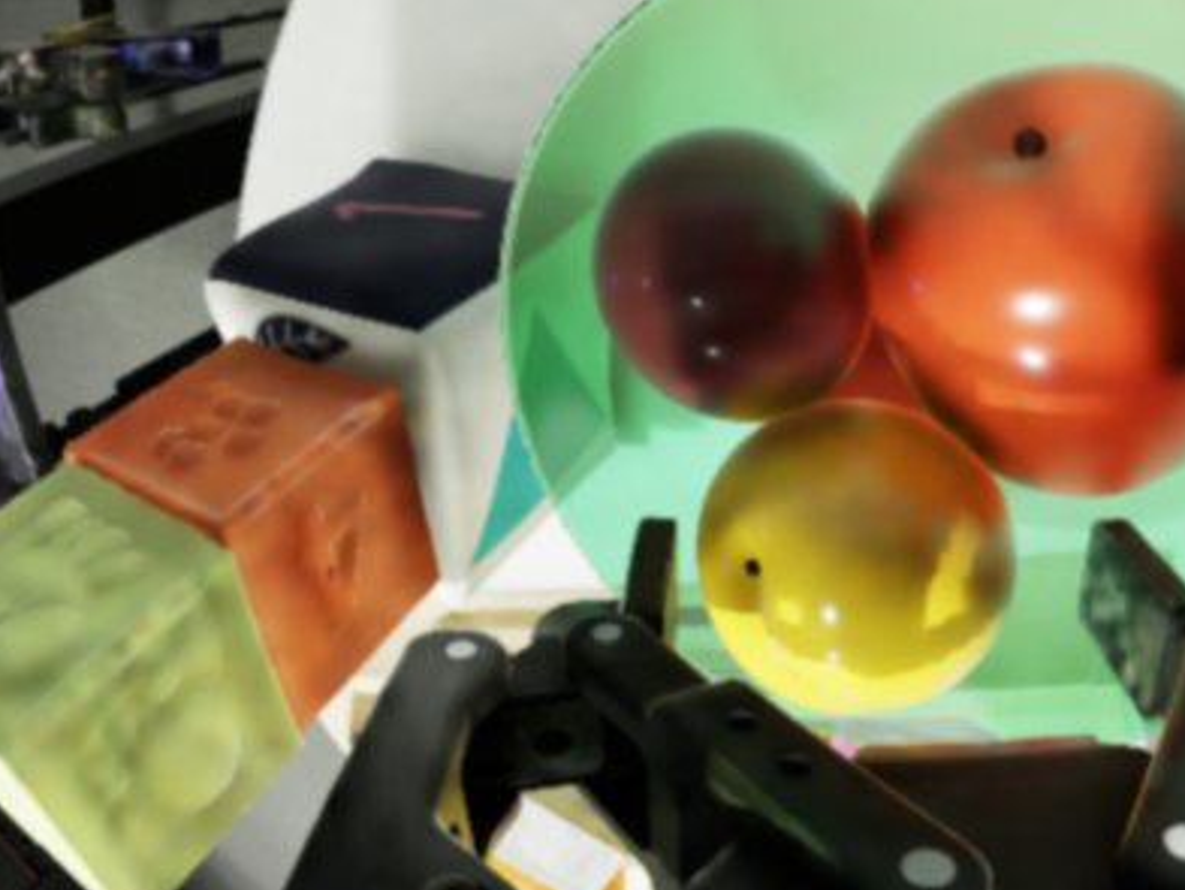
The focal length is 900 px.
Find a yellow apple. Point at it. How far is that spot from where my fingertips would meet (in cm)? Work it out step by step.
Where the fingertips would meet: pixel (881, 544), depth ≈ 17.1 cm
Yellow apple: pixel (872, 508), depth ≈ 13.8 cm
Forward = object depth - fingertip depth = 13.8 - 17.1 = -3.3 cm
Right of the fingertips ≈ -0.8 cm
Down from the fingertips ≈ -1.1 cm
Distance = √(forward² + right² + down²) = √((-3.3)² + (-0.8)² + (-1.1)²) = 3.6 cm
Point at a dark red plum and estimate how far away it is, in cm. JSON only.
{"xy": [767, 242], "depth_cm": 13.6}
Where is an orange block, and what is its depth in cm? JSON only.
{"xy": [287, 511], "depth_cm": 15.2}
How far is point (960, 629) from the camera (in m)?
0.139
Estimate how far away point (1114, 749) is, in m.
0.093
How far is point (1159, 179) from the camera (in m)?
0.115
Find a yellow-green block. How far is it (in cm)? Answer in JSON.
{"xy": [88, 722], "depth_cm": 11.0}
